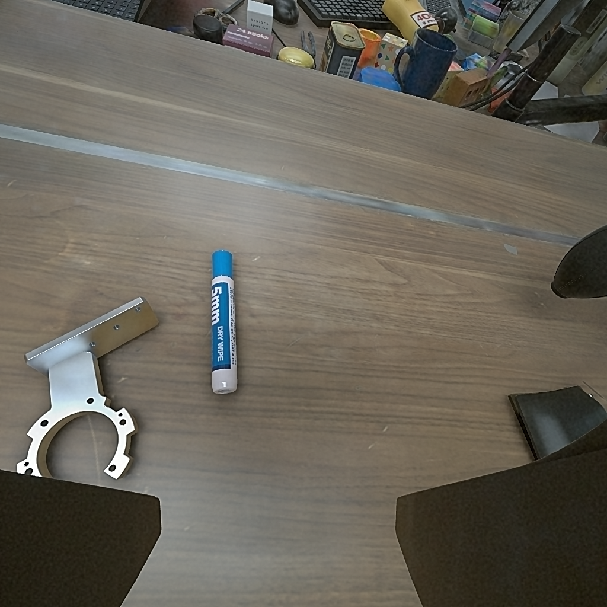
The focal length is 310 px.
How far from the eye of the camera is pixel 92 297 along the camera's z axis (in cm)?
24.0

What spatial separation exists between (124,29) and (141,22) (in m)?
0.281

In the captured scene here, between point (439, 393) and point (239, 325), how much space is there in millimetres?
178

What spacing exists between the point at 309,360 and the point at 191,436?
0.334 ft

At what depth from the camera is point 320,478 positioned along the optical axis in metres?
0.212

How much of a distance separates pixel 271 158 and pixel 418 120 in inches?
10.26

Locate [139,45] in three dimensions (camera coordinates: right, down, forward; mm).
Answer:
(-220, -347, 413)

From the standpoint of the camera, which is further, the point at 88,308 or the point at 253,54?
the point at 253,54

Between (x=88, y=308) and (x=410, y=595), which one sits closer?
(x=410, y=595)

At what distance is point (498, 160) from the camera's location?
0.455m

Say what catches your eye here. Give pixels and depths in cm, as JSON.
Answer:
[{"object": "dark blue mug", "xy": [421, 67], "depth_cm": 61.5}]

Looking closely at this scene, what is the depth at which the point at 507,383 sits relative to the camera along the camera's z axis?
0.910 feet

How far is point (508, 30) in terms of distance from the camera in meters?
0.849

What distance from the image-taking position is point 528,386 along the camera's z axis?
0.919 feet

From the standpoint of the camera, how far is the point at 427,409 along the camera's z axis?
0.823 ft

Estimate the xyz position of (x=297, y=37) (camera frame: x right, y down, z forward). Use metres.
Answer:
(-0.015, -0.626, 0.723)

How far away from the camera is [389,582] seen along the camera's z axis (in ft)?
0.631
